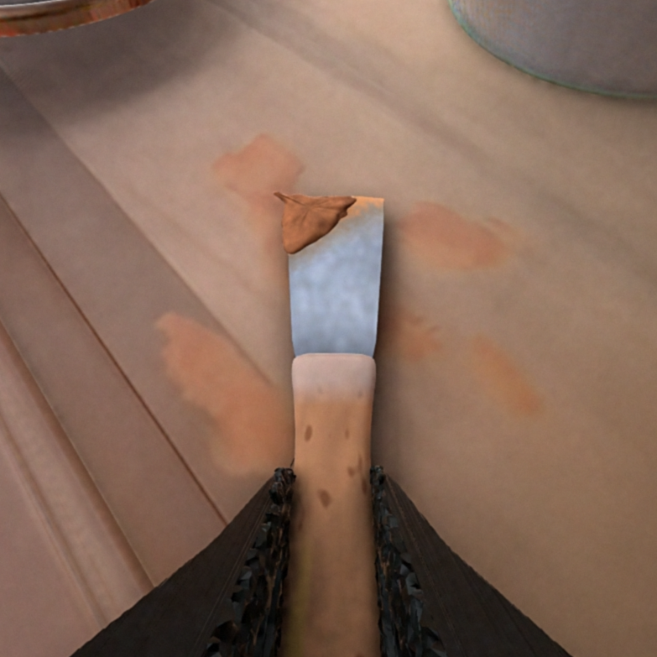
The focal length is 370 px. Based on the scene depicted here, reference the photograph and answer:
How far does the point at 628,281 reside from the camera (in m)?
0.131

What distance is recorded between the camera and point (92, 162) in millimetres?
168

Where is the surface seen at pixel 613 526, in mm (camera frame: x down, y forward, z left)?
(55, 100, -79)

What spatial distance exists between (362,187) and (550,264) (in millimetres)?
78

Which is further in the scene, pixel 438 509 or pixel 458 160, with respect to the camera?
pixel 458 160

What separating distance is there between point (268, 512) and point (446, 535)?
60 mm

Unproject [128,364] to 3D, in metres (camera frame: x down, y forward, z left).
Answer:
(0.013, 0.127, 0.069)

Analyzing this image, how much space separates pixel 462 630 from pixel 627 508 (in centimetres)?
9.3

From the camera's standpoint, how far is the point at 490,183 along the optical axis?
15.2 cm

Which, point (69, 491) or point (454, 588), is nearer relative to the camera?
point (454, 588)

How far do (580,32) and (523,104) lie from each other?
29 mm

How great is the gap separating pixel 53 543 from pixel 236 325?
8.2 centimetres

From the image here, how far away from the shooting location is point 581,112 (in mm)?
166

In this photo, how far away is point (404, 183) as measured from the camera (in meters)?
0.154

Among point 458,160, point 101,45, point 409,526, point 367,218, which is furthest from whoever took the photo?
point 101,45

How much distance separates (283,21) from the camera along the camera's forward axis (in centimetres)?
20.4

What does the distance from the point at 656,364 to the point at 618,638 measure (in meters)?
0.079

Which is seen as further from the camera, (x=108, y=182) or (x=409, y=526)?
(x=108, y=182)

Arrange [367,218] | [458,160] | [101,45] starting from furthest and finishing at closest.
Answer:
[101,45] > [458,160] > [367,218]

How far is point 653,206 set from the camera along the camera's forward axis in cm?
14.3

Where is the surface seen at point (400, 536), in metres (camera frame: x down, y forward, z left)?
(0.036, 0.061, -0.012)

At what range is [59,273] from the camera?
0.144 metres

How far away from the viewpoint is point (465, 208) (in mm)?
147
